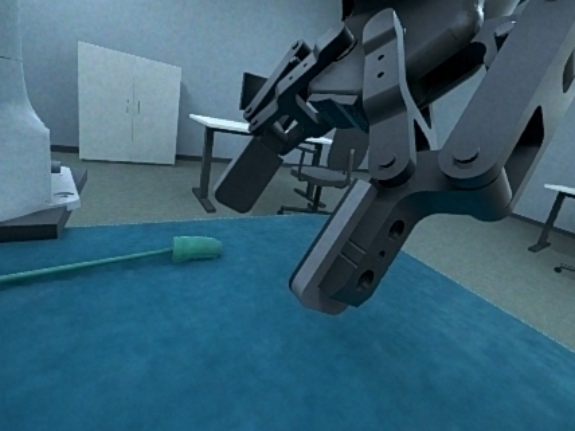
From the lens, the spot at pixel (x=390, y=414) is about 157 mm away.
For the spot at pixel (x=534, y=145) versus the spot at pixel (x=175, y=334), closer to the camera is the spot at pixel (x=534, y=145).
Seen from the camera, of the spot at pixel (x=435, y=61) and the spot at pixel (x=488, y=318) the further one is the spot at pixel (x=488, y=318).
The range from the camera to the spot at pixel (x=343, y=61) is 105 mm.
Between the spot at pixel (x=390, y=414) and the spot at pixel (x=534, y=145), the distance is 162 mm.
